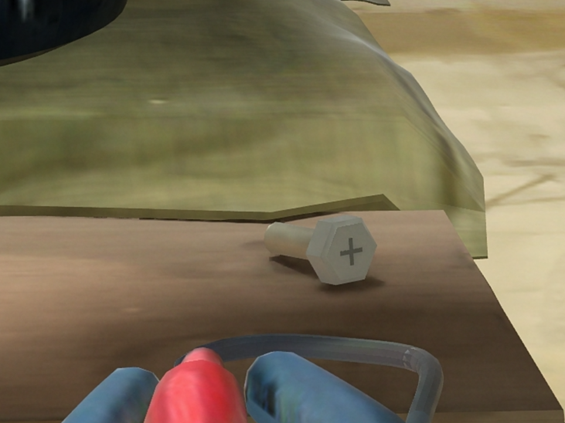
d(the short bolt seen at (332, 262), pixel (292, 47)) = 140 mm
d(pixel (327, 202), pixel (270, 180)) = 35 mm
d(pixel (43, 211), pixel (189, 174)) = 48 mm
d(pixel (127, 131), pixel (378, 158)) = 44 mm
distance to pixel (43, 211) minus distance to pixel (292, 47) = -101 mm
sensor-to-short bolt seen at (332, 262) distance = 553 mm
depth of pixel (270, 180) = 626 mm
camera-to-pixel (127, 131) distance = 634 mm
